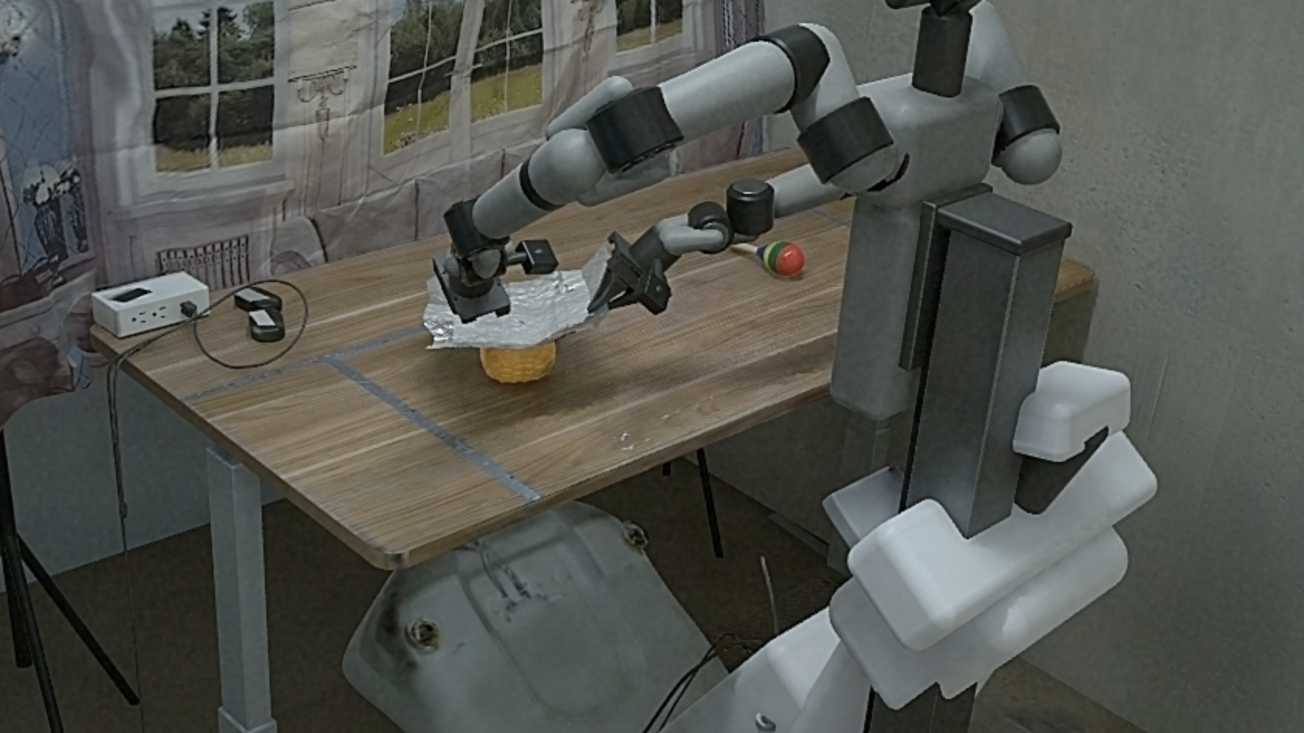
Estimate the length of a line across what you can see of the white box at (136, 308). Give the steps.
Physical size ≈ 15.6 cm
Endpoints: (94, 319), (208, 291)
Size in the image = √((208 − 94)² + (319 − 291)²) = 117 px
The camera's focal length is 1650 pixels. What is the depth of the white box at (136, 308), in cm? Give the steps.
Depth = focal length × physical size / size in the image = 1650 × 15.6 / 117 = 220.0 cm
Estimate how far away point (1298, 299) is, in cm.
263.6
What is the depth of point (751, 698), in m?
2.544
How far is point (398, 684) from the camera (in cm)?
285.2
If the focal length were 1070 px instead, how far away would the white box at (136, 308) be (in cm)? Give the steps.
Depth = focal length × physical size / size in the image = 1070 × 15.6 / 117 = 142.7 cm
